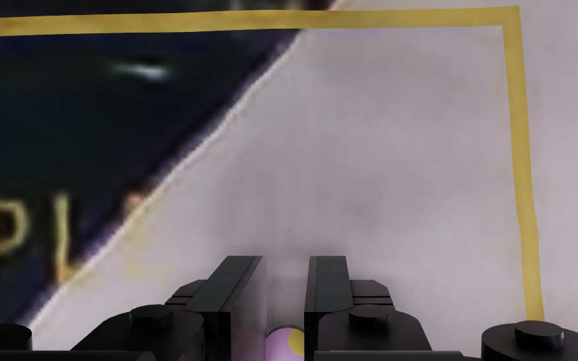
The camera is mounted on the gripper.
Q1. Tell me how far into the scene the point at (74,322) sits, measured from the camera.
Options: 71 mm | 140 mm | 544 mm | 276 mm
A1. 140 mm

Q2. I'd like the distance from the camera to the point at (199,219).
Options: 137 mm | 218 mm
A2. 137 mm

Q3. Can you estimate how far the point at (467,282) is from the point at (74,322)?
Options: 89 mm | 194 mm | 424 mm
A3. 89 mm

